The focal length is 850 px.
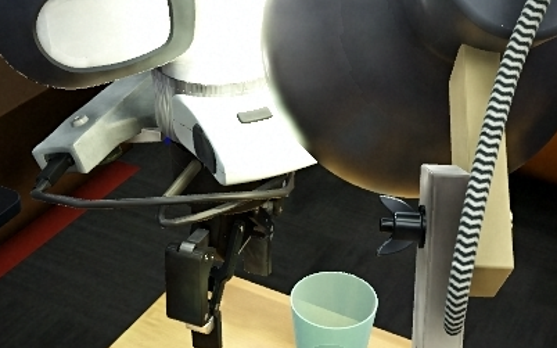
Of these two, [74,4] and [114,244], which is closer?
[74,4]

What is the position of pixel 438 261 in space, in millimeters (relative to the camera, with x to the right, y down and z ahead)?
(48, 26, 257)

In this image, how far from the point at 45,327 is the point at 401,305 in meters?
0.796

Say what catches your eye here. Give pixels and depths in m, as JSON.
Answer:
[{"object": "desk lamp cord", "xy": [484, 178], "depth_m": 0.243}]

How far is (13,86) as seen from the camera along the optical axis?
6.970 feet

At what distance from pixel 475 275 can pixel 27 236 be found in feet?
6.636

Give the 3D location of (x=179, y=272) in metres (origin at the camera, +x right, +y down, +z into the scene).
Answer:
(-0.065, 0.064, 0.558)

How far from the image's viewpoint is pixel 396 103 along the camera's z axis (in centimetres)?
33.0

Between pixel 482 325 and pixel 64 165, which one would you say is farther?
pixel 482 325

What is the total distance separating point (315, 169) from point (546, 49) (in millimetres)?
2102

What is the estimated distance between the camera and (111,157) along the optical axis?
574 mm

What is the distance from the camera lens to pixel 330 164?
38.5 centimetres

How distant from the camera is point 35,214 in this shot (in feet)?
7.220

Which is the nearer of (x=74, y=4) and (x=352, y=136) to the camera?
(x=352, y=136)

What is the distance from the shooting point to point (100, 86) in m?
2.303

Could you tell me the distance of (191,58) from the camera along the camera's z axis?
50.0 cm

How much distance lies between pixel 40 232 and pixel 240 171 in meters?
1.782

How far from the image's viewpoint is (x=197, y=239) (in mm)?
565
